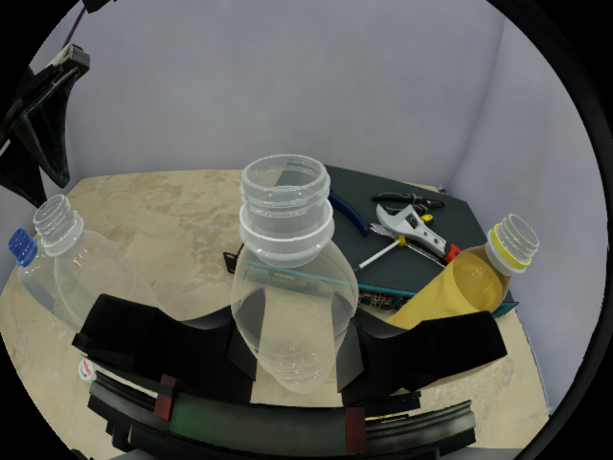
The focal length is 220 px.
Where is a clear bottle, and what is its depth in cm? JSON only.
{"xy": [280, 301], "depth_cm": 7.2}
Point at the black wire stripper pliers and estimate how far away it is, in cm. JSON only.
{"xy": [426, 205], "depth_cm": 38.4}
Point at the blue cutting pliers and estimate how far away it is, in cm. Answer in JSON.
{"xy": [357, 218], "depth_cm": 32.1}
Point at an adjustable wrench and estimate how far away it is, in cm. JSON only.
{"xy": [421, 235], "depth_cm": 28.5}
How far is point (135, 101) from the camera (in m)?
0.359
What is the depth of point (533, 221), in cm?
29.5
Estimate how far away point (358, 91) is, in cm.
40.9
